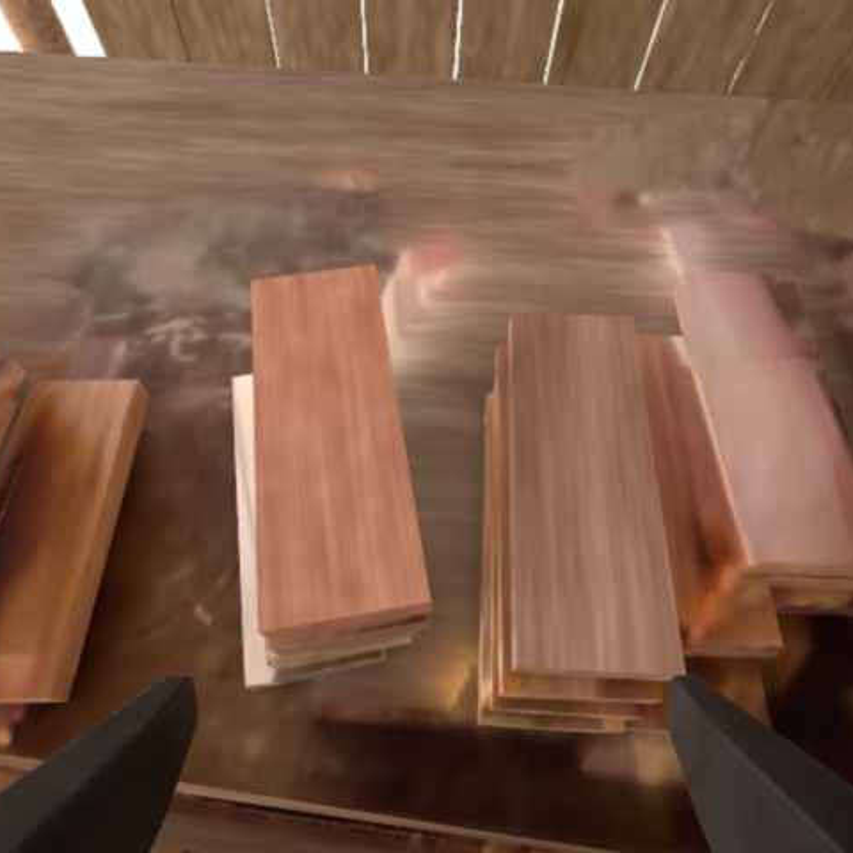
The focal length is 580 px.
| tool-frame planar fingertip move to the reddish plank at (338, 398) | Left by 1.9 inches, up by 0.4 inches. |
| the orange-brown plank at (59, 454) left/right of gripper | Left. |
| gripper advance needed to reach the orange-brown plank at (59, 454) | 10.3 inches. |
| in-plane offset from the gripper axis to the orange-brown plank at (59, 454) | Left by 9.4 inches, down by 1.6 inches. |
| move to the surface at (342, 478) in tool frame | Left by 1.7 inches, down by 0.8 inches, forward by 6.6 inches. |
